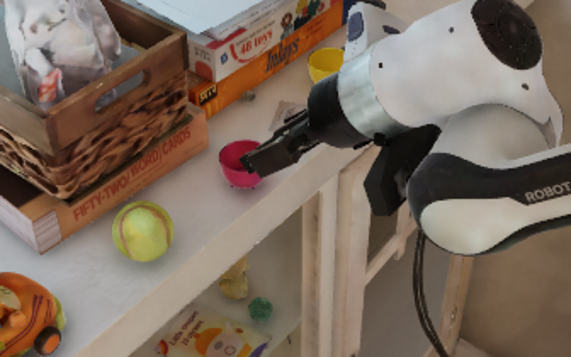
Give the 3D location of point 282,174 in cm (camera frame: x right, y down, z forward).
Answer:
(-0.3, -0.5, 105.6)

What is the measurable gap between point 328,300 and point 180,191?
0.431 m

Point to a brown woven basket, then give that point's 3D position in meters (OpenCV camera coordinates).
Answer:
(62, 136), at (-0.216, -0.040, 0.869)

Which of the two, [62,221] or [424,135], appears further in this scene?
[62,221]

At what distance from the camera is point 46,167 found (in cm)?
89.6

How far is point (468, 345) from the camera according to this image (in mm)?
2092

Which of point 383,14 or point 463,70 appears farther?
point 383,14

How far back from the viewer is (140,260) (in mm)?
932

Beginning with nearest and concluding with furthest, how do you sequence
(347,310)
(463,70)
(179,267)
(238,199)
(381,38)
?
(463,70) < (381,38) < (179,267) < (238,199) < (347,310)

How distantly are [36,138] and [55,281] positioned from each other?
15.8 cm

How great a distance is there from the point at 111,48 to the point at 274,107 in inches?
11.18

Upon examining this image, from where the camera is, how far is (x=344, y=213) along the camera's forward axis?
49.70 inches

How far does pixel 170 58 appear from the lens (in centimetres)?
94.8

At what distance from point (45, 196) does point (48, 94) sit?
13.8 centimetres

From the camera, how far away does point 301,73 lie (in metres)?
1.208

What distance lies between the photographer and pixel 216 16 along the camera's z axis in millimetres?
1096

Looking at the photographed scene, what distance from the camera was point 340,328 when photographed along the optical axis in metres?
1.430

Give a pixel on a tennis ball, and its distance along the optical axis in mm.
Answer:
(133,232), 910 mm

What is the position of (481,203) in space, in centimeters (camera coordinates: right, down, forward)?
(15.5, 2.0, 70.5)
